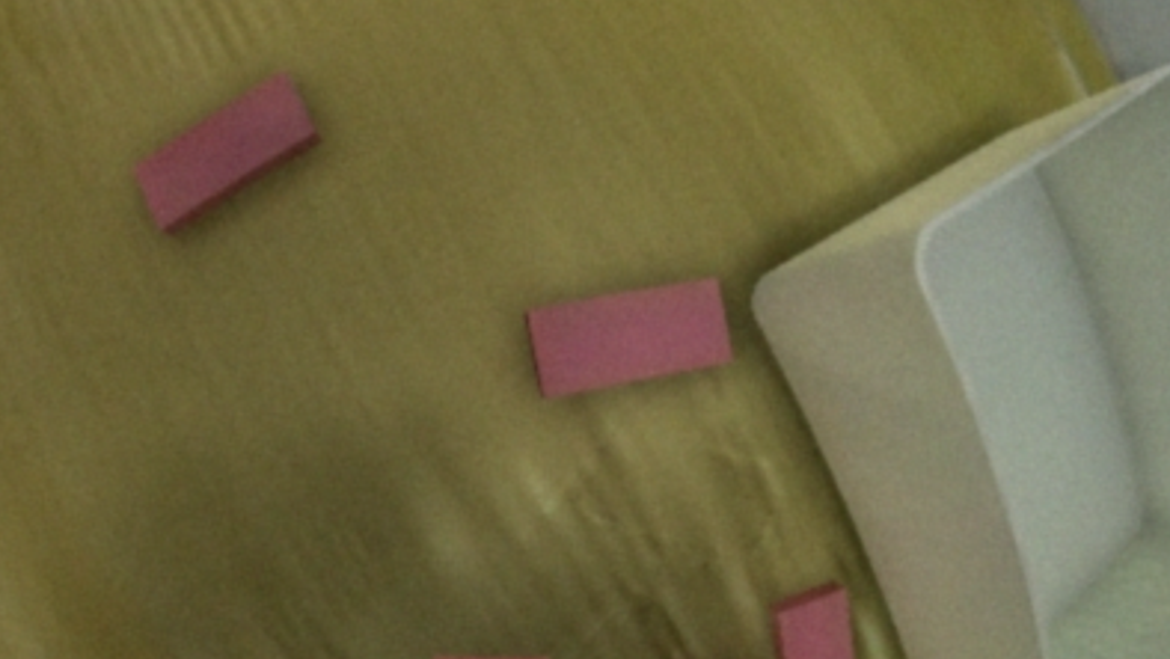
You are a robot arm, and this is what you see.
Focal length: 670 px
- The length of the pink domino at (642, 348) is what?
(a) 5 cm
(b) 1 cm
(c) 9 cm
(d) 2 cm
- (a)
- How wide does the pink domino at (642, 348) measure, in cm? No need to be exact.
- 2 cm.
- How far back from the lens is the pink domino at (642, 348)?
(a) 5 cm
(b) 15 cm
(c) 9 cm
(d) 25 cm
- (b)
